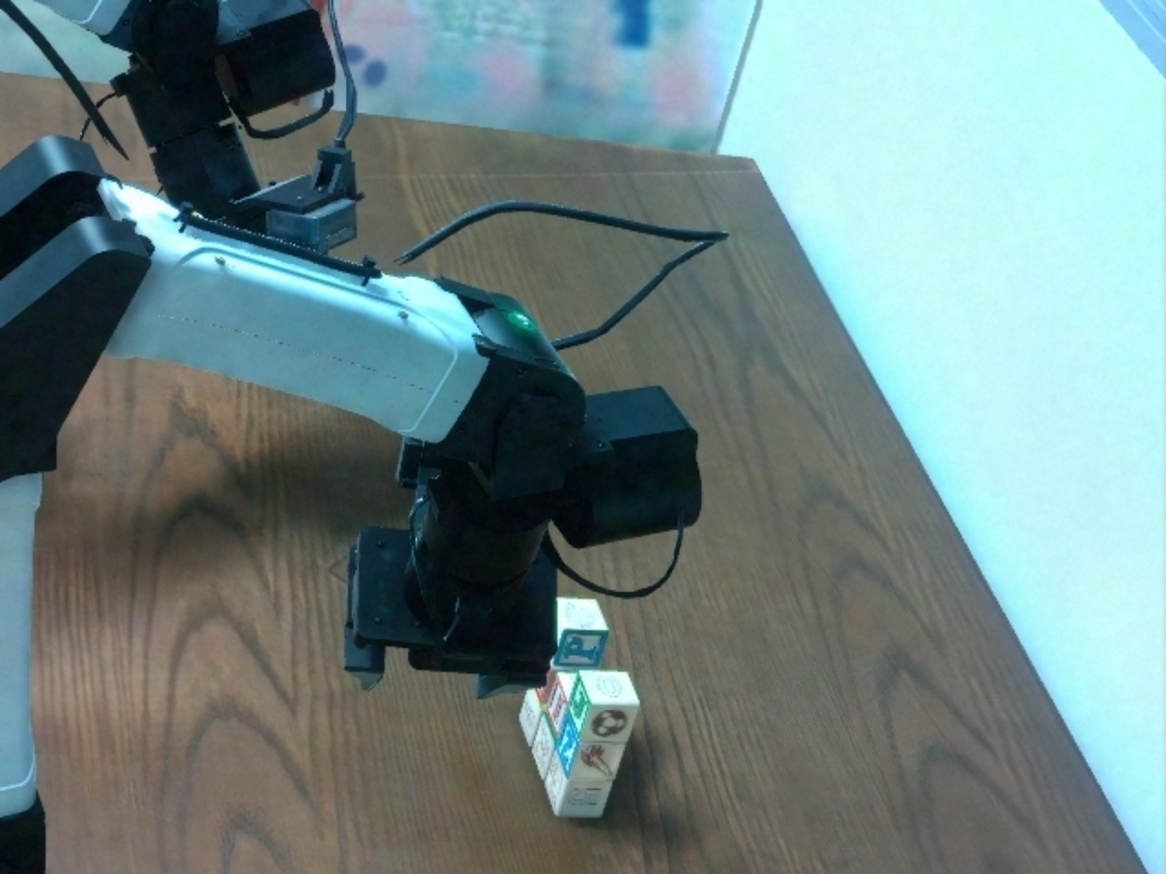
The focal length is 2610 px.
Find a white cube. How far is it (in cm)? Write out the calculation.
Pixel: (614, 696)
Edge pixels: (603, 672), (603, 741)
Apparent size = 741 - 672 = 69 px
Real size ~ 4.0 cm
Distance from the camera = focal length * real size / apparent size = 2610 * 4.0 / 69 = 151.3 cm
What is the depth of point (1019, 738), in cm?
172.4
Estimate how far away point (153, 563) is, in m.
1.65
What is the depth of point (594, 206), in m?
2.21
